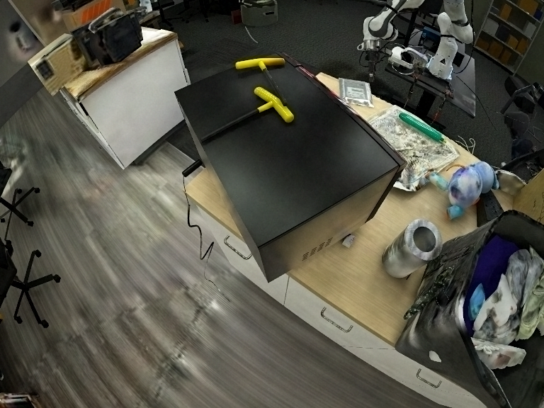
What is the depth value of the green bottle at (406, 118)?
87.4 centimeters
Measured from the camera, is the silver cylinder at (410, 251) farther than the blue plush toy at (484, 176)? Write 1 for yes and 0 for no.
0
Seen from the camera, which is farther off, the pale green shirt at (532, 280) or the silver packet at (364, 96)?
The silver packet
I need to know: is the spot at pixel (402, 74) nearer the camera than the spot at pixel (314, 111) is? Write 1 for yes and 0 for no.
0
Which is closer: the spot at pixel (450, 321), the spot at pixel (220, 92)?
The spot at pixel (450, 321)
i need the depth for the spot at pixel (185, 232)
162.9 centimeters
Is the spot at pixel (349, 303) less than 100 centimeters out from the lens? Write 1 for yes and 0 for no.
1
